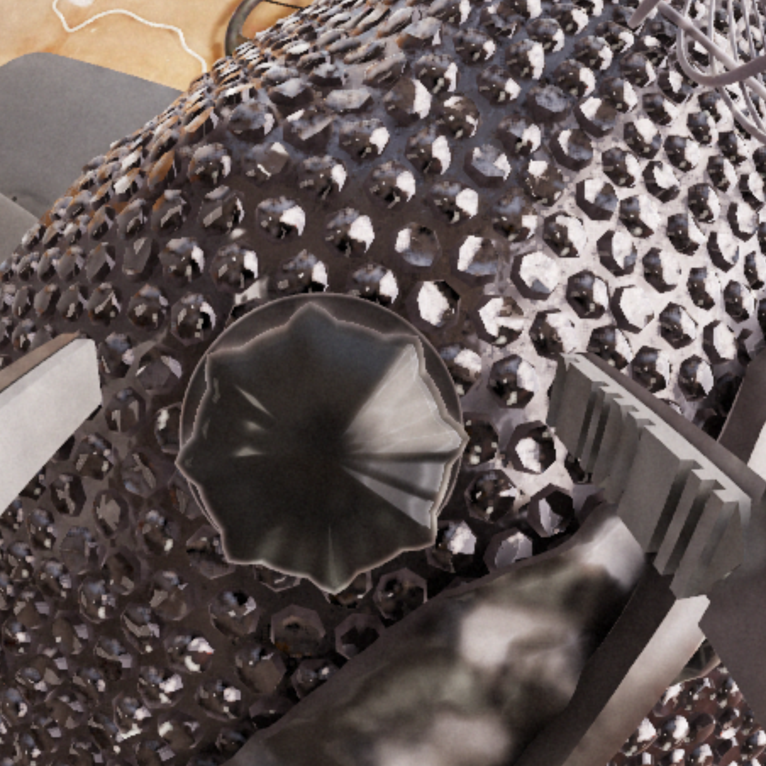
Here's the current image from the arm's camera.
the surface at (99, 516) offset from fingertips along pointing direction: 0.8cm.
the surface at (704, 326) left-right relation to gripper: Right.
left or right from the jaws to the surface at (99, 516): Left.
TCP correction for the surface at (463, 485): 2.5cm to the right, 2.3cm down.
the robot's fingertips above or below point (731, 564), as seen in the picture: Above.
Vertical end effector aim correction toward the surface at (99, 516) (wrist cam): Down.
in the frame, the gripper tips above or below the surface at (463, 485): Above.
